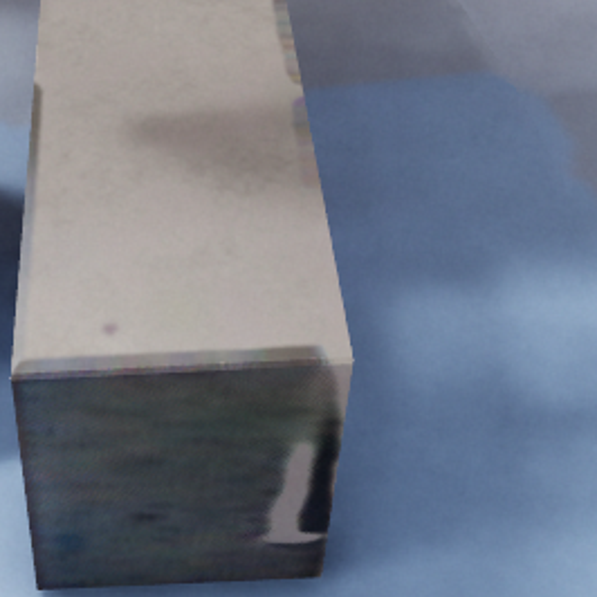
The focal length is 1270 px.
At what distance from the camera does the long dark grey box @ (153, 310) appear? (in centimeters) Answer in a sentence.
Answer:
The distance from the camera to the long dark grey box @ (153, 310) comes out to 29.1 centimetres.
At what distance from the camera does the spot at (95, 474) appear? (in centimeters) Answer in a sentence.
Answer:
The distance from the camera to the spot at (95, 474) comes out to 30.5 centimetres.
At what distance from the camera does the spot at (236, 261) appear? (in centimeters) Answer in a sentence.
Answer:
The distance from the camera to the spot at (236, 261) comes out to 30.2 centimetres.
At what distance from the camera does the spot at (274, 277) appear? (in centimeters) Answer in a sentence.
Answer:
The distance from the camera to the spot at (274, 277) comes out to 30.0 centimetres.
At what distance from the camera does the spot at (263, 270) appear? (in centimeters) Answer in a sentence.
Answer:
The distance from the camera to the spot at (263, 270) comes out to 30.1 centimetres.
